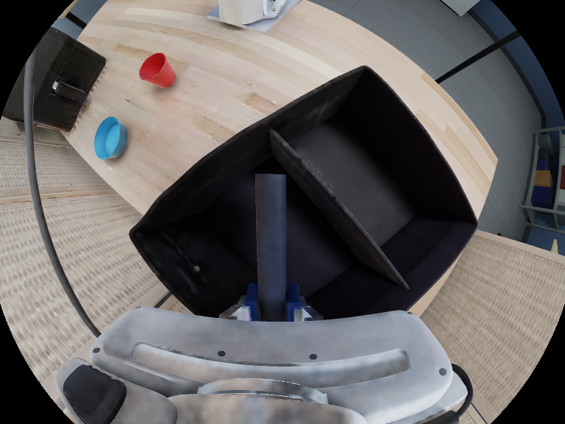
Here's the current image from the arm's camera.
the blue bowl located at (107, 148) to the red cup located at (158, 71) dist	10 in
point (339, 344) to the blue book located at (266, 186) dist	4 in
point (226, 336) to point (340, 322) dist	3 in
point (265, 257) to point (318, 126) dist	14 in
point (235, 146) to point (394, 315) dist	9 in
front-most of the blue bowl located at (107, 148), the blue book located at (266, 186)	the blue book
